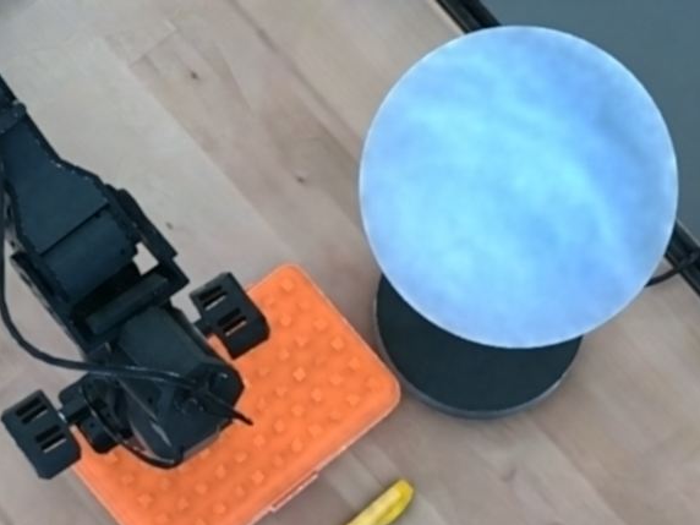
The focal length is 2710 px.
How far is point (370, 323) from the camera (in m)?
1.96
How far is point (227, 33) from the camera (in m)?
2.00
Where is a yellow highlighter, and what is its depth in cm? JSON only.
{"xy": [368, 519], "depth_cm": 191.8}
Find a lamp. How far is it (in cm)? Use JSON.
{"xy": [539, 193], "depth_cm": 158.5}
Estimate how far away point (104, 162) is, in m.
1.97
